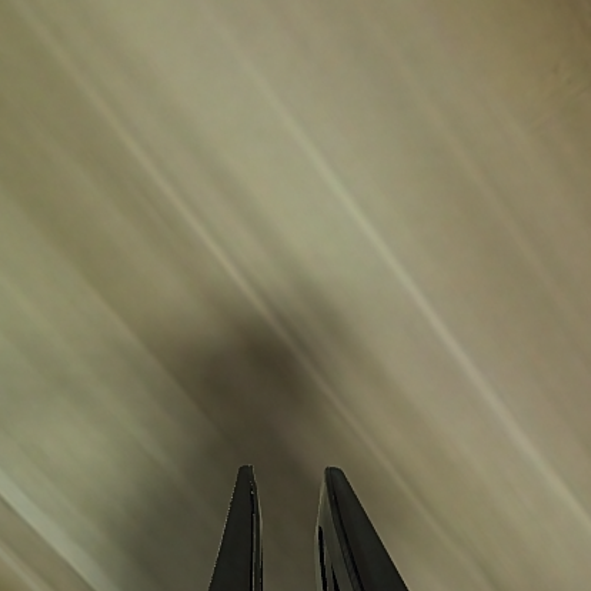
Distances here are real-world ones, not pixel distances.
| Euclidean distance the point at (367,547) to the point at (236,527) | 1.0 inches |
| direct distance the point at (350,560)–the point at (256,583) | 0.7 inches |
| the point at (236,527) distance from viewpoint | 3.6 inches |
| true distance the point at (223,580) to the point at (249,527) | 0.5 inches |
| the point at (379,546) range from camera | 3.6 inches |
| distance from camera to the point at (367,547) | 3.6 inches |
